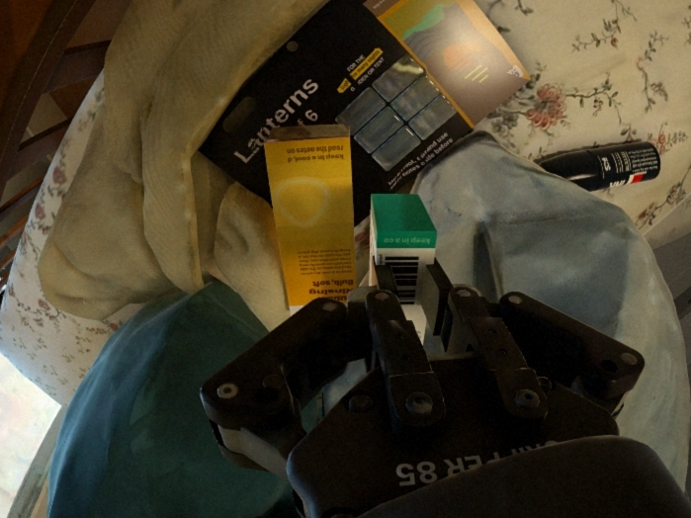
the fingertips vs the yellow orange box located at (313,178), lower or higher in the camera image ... lower
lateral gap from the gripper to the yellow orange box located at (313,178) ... left 4.3 cm
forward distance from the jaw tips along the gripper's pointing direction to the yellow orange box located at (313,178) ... 5.3 cm
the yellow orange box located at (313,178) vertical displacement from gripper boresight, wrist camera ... up 3.6 cm
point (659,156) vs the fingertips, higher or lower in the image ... higher
